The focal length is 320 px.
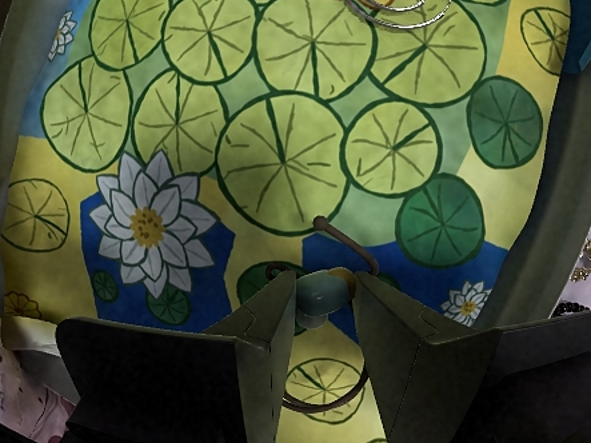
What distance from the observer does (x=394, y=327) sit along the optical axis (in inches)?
2.80

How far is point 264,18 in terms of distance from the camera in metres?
0.11

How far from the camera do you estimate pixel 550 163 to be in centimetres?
10.7

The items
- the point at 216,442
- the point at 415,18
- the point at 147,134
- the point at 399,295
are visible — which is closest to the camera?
the point at 216,442

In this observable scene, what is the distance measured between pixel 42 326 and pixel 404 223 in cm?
19.1

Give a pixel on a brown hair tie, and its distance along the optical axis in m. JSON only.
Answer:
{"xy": [327, 287], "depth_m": 0.099}

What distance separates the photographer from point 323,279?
103 mm

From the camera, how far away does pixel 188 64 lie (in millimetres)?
119

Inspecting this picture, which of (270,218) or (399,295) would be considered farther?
(270,218)

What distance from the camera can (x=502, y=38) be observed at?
0.10m

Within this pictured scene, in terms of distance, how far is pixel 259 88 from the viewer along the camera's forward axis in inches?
4.70

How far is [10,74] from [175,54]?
8.9 cm

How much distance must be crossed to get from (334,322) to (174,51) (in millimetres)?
138

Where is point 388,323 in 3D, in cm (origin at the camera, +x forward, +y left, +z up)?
(7.4, -2.3, -2.5)

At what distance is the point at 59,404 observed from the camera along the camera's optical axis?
14.6cm

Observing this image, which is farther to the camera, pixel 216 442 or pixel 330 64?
pixel 330 64

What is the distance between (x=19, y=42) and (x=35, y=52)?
0.01 m

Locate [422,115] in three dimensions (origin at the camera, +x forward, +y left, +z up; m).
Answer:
(0.116, -0.050, 0.041)
